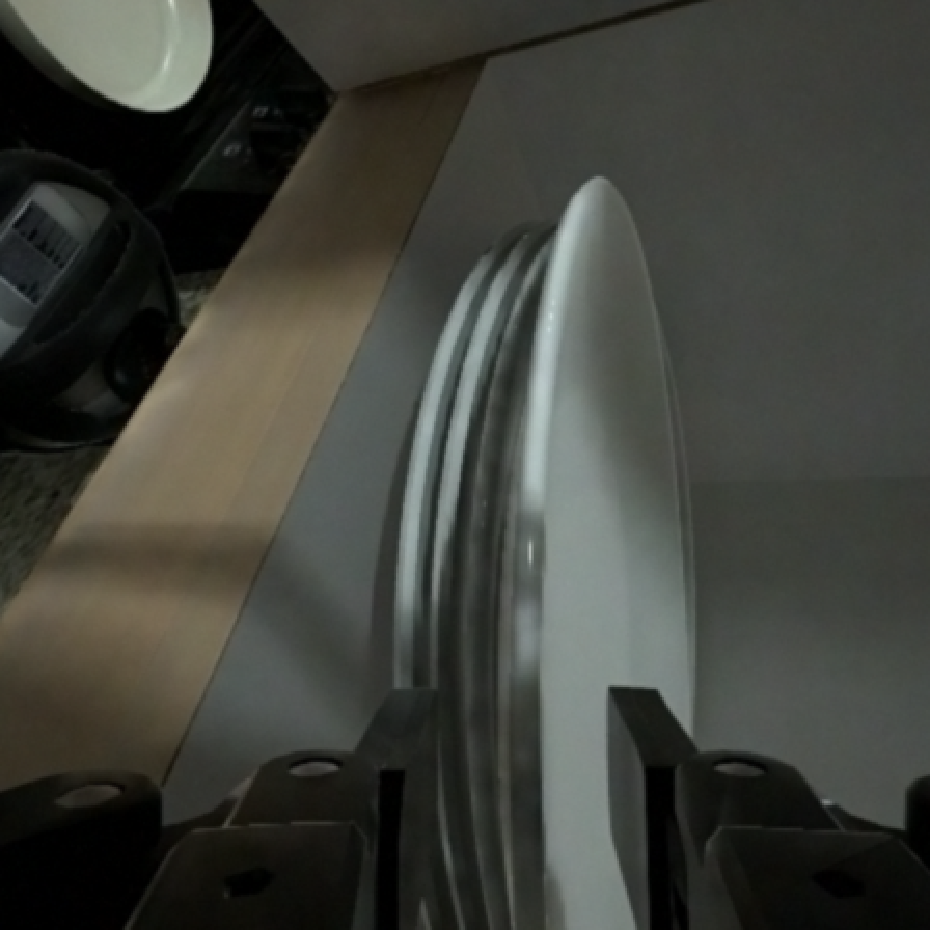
> how far from the spot at pixel (470, 673) are the gripper tips right now
In cm, please. A rough figure will do.
4
> Determine the axial distance between the fingertips and the spot at pixel (351, 17). In cm, please. A rough figure will do.
13
> Would the jaws have to travel up or down in the wrist-cam image to be aimed directly at the spot at pixel (351, 17)?
up
> Gripper needs to go left or right to reach the spot at pixel (351, 17)?
left
